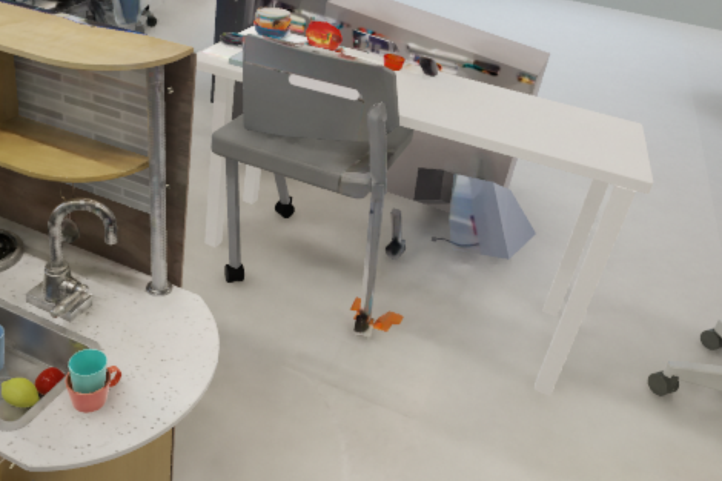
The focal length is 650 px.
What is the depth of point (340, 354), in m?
1.814
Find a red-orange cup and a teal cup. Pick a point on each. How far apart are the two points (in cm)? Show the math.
Red-orange cup: at (94, 401), depth ~ 84.9 cm
Teal cup: at (91, 380), depth ~ 83.3 cm
Gap across the image ~ 3.3 cm
Depth gap = 84.9 - 83.3 = 1.6 cm
Total distance = sqrt(gap across the image**2 + depth gap**2) = sqrt(3.3**2 + 1.6**2) = 3.7 cm
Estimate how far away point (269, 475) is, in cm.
144.8
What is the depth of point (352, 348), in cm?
184.2
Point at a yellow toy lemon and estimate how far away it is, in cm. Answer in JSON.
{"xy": [16, 388], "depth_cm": 92.1}
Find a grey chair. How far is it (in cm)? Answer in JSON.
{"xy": [289, 86], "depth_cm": 167.0}
